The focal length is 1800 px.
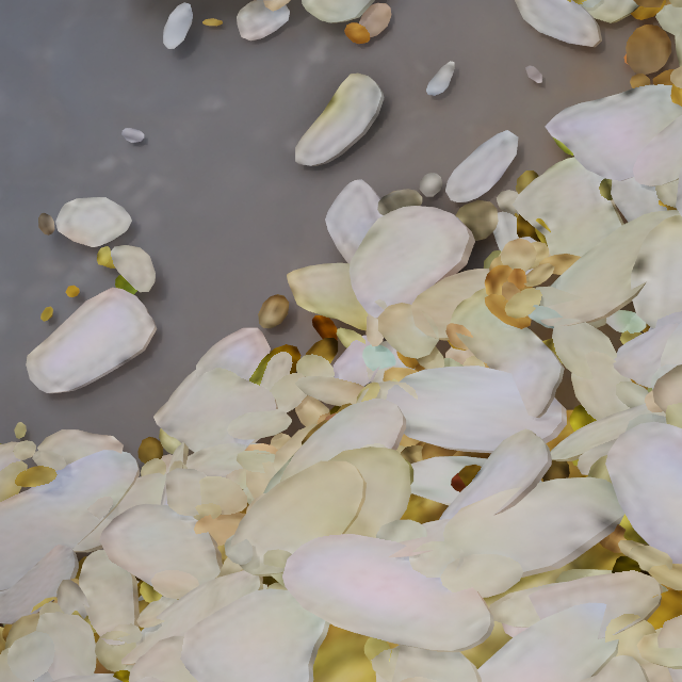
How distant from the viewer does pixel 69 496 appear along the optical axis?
0.447 m

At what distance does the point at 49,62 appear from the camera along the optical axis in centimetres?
50.0

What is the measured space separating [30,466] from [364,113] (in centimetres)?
12.9

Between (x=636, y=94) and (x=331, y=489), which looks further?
(x=636, y=94)

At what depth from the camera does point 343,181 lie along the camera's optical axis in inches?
19.00

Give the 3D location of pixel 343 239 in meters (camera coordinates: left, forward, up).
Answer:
(-0.001, 0.474, 0.027)

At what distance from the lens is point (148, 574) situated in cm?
39.5

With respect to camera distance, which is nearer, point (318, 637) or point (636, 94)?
point (318, 637)

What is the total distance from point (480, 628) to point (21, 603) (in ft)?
0.400

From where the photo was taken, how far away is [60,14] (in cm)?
50.4

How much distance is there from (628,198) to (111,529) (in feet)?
0.508

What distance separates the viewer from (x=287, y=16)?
0.497 meters

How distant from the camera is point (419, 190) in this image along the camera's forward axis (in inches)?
18.91

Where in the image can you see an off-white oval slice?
[407,236]

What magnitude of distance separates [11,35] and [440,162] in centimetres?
12.7

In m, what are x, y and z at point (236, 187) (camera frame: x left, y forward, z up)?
(0.028, 0.484, 0.041)

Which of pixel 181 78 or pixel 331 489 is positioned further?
pixel 181 78

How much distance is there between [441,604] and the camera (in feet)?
1.150
